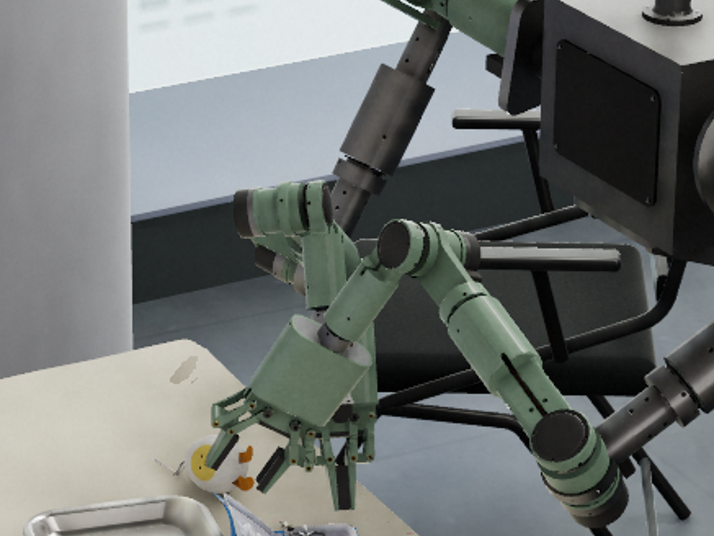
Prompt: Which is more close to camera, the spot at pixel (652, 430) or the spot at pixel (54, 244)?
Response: the spot at pixel (652, 430)

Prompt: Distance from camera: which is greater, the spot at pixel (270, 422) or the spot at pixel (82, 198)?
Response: the spot at pixel (82, 198)

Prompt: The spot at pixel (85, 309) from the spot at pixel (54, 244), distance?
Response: 0.15 m

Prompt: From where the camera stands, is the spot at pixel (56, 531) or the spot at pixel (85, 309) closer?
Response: the spot at pixel (56, 531)

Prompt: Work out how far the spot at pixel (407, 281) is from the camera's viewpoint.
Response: 5.37 m

